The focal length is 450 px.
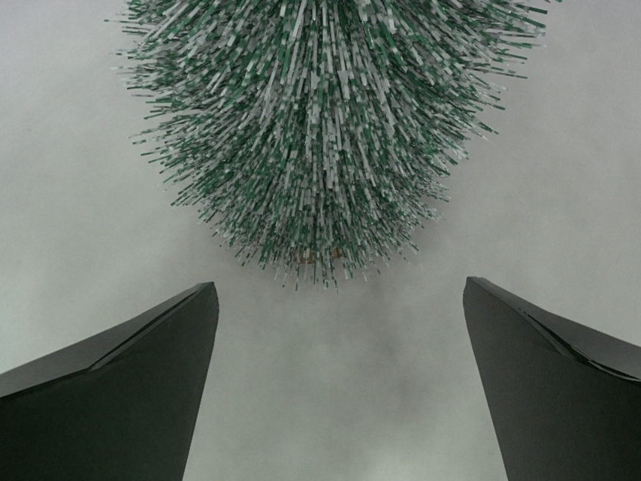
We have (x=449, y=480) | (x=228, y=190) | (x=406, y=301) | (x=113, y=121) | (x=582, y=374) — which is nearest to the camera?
(x=582, y=374)

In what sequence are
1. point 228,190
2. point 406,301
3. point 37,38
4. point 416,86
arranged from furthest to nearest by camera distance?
point 37,38
point 406,301
point 228,190
point 416,86

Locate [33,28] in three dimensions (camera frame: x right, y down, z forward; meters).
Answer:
(-0.184, -0.137, 0.294)

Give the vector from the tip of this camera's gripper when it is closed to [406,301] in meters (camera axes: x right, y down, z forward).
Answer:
(0.039, 0.021, 0.092)

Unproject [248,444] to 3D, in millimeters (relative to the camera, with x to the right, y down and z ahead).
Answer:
(-33, 95, 209)

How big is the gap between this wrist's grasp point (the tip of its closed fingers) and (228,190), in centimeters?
5.0

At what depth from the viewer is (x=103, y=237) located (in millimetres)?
244

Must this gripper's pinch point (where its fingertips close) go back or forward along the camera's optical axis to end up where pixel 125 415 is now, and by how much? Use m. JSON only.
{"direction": "back", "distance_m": 0.051}

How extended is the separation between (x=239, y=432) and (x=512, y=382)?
0.144 meters

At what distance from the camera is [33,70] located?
282 millimetres

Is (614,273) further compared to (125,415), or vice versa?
(614,273)

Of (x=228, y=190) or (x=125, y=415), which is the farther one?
(x=228, y=190)

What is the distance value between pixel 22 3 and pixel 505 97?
1.055ft

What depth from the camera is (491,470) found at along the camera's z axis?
20.7cm

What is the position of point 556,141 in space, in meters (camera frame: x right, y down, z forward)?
(0.146, -0.061, 0.274)

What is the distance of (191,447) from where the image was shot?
20.8cm

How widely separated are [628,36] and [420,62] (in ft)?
0.984

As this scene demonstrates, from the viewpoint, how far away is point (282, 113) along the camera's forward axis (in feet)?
0.407

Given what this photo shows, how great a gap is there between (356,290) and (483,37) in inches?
5.84

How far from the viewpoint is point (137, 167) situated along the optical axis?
26.0 cm

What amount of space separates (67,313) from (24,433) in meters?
0.187

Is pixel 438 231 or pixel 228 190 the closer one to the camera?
pixel 228 190

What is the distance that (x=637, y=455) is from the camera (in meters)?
0.063

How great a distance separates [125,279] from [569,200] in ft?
0.828

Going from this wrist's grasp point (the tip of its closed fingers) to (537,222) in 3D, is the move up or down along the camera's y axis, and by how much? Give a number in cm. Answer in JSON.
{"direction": "up", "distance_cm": 2.2}

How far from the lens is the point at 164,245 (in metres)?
0.243

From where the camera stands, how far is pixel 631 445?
64 millimetres
